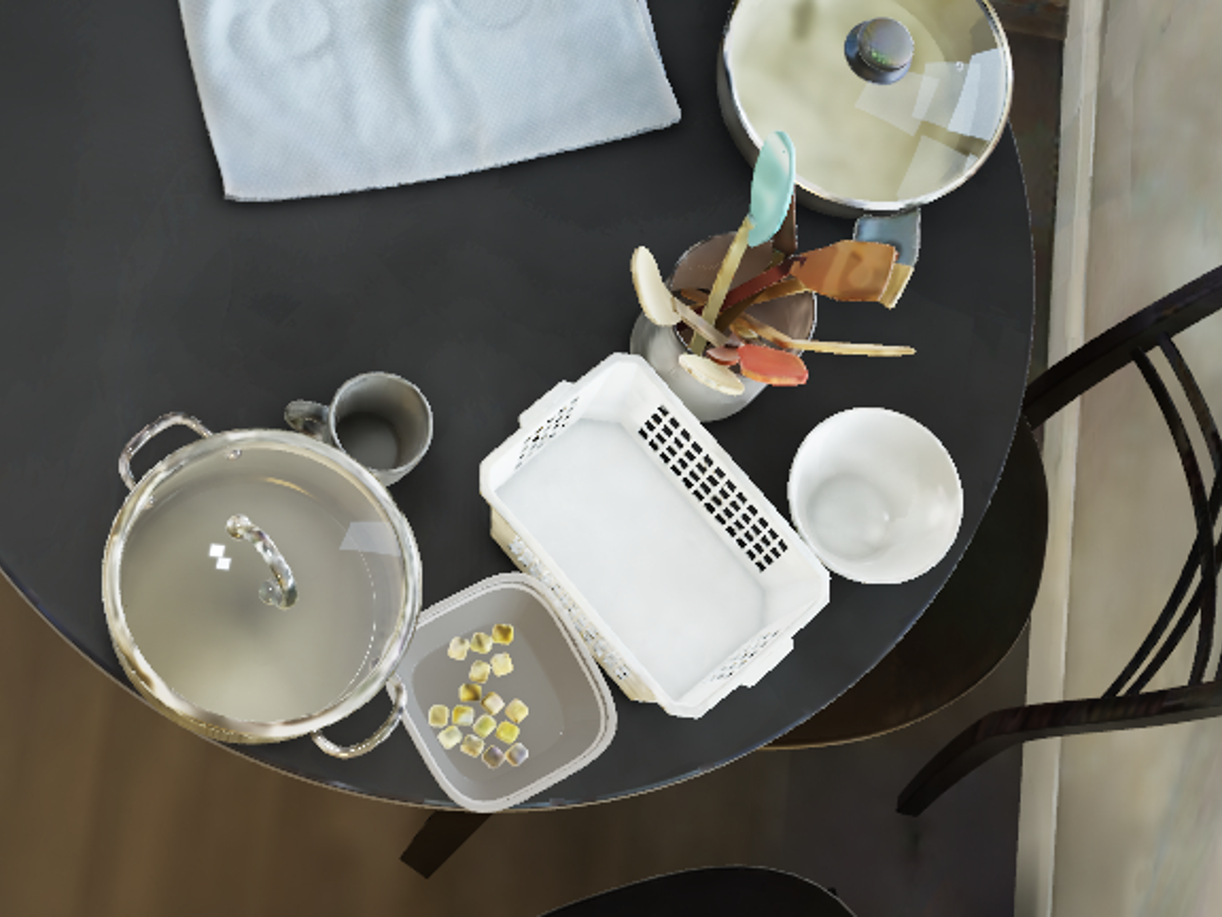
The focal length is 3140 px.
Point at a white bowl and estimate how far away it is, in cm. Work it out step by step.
Pixel: (864, 472)
Endpoints: (876, 407), (876, 583)
Apparent size = 583 - 407 = 176 px
Real size ≈ 15.6 cm
Distance from the camera = focal length · real size / apparent size = 3140 · 15.6 / 176 = 278.3 cm
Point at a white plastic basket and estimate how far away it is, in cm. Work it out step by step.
Pixel: (692, 576)
Endpoints: (532, 405), (763, 675)
Apparent size = √((763 - 532)² + (675 - 405)²) = 355 px
Real size ≈ 30.1 cm
Distance from the camera = focal length · real size / apparent size = 3140 · 30.1 / 355 = 266.2 cm
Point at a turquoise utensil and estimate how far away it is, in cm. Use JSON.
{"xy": [775, 156], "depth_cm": 264.1}
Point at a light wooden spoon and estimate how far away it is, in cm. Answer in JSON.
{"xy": [654, 300], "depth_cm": 261.9}
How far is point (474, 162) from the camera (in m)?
2.822
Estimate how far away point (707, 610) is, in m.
2.774
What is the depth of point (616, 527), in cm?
277.3
